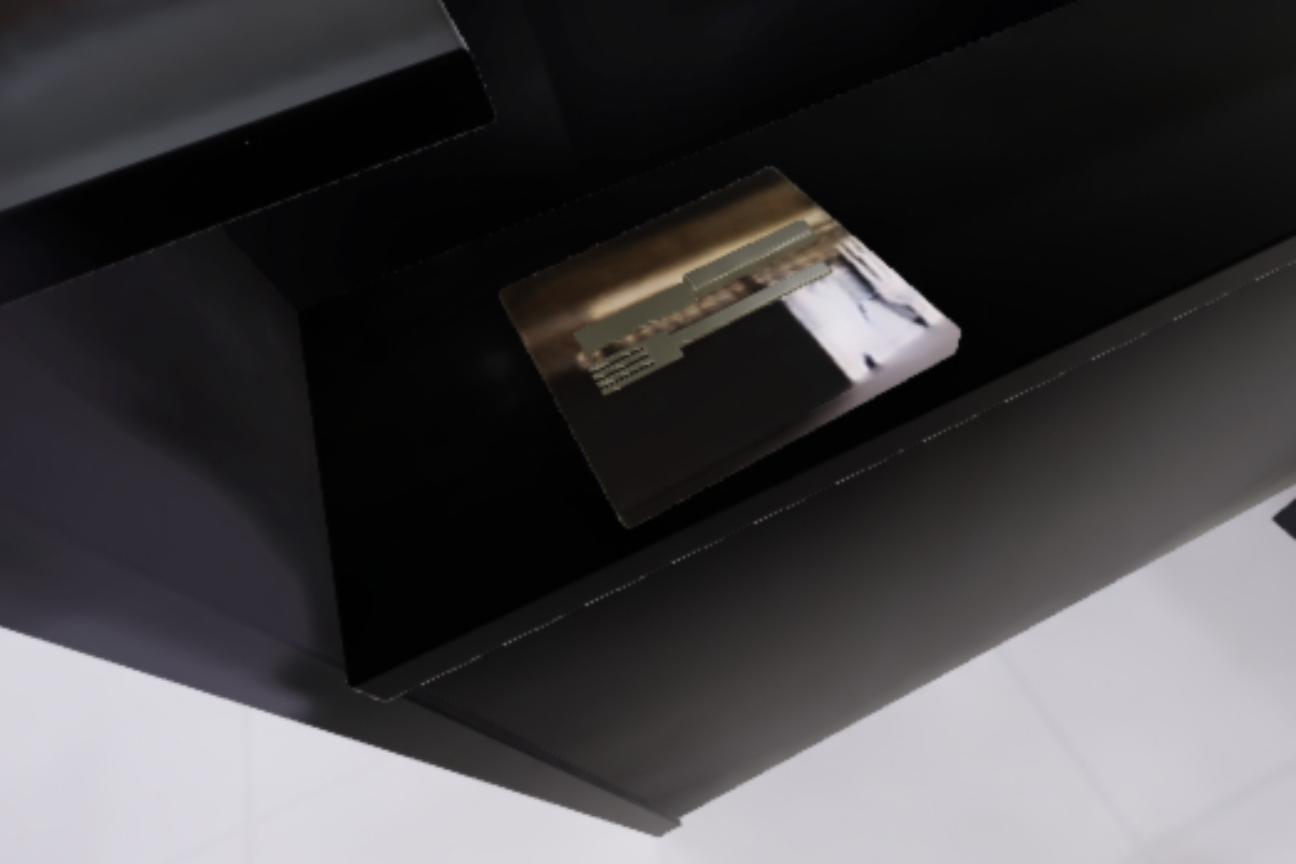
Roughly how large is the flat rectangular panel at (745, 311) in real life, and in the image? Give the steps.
True size ≈ 18.5 cm
Endpoints: (561, 411), (866, 247)
Size in the image = √((866 − 561)² + (411 − 247)²) = 346 px
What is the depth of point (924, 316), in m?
0.319
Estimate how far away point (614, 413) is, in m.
0.312
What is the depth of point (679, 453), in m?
0.294
